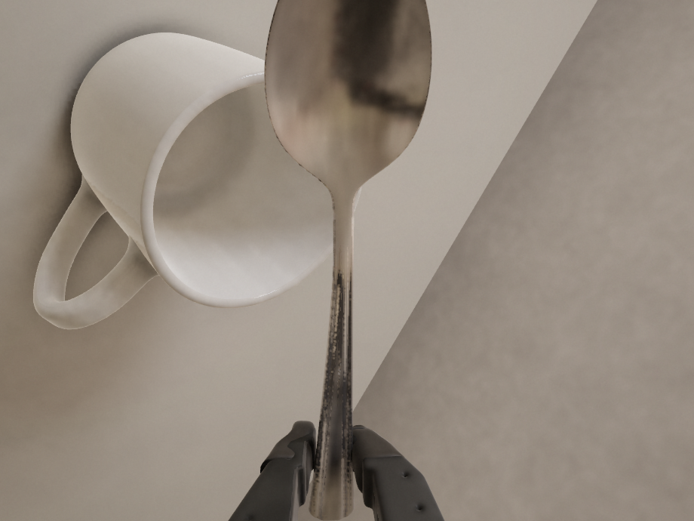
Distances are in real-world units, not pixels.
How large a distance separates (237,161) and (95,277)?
86 mm

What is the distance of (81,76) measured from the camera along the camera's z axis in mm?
215

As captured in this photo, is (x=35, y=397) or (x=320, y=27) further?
(x=35, y=397)

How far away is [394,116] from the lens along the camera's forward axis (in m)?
0.114

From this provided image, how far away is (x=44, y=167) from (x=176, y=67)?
8.5cm

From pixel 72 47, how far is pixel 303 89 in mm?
145

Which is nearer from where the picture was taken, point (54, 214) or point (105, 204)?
point (105, 204)

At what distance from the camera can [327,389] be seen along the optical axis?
0.131 metres

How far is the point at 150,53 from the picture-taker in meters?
0.192

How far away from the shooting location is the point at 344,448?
14.2 centimetres

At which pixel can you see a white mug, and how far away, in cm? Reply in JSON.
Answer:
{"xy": [177, 172], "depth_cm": 25.4}

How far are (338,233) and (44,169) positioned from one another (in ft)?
0.536

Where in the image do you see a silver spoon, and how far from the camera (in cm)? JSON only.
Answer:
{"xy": [360, 72], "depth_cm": 11.0}

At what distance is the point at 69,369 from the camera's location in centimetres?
27.1

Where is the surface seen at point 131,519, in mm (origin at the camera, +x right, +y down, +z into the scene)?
(-135, 162, 348)

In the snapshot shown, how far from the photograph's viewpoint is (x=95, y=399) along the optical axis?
289mm

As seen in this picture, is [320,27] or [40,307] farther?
[40,307]

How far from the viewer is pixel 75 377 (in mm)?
276

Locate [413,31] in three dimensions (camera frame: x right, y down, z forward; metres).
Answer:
(0.012, -0.042, 0.102)
